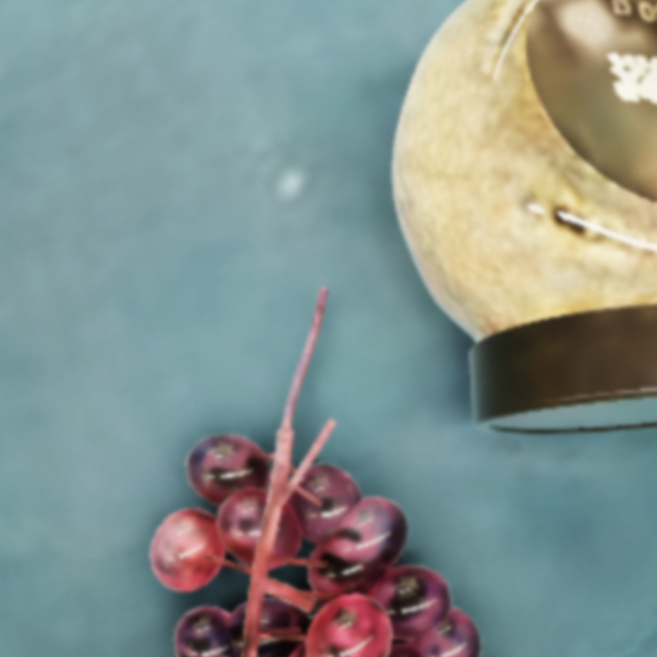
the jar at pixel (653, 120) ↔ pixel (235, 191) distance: 4.5 in
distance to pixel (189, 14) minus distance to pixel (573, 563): 1.4 in
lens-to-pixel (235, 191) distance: 8.0 in
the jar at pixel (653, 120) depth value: 5.0 in
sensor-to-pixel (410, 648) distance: 6.4 in
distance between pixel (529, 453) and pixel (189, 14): 6.3 in
